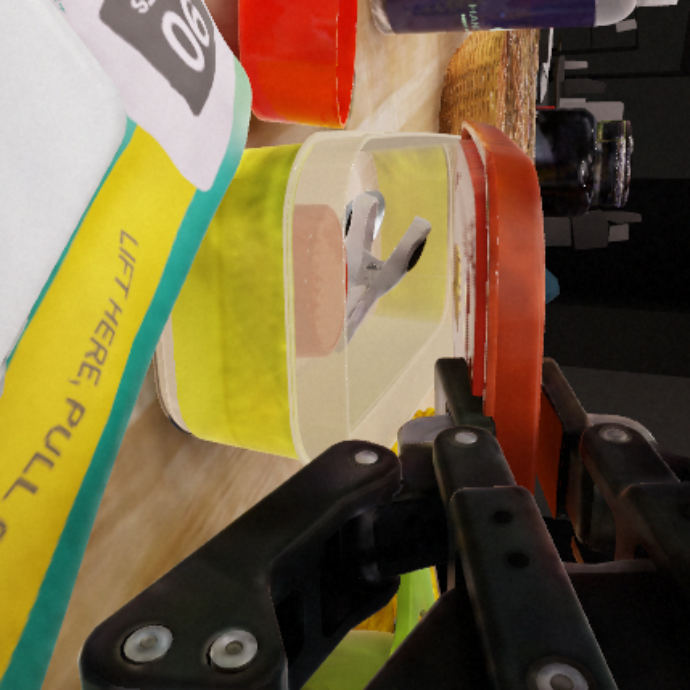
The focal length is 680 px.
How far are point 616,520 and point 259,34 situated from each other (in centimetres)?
19.4

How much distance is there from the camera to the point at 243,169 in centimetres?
20.4

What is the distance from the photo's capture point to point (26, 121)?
10.9 cm

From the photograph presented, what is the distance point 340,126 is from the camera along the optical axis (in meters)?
0.260

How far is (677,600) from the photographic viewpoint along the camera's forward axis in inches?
3.38

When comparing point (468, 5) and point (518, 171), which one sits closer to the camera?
point (518, 171)

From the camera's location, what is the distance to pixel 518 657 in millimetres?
73

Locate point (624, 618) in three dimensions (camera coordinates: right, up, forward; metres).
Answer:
(0.035, -0.034, 0.086)

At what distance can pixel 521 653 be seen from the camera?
0.073 m

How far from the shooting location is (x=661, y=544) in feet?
0.297

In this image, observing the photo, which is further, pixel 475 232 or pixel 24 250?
pixel 475 232

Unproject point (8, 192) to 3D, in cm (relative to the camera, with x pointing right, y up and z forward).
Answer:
(-5.1, 2.4, 10.7)

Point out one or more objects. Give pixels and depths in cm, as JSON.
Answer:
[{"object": "red plastic lid", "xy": [481, 238], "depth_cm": 14.2}, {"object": "clip", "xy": [377, 283], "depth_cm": 35.5}]

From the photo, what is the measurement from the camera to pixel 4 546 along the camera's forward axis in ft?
0.385

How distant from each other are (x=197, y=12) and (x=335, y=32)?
0.085 meters

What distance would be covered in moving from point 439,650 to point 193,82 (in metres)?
0.123

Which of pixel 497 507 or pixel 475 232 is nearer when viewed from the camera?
pixel 497 507

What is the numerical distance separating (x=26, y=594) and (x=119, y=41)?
0.100 meters
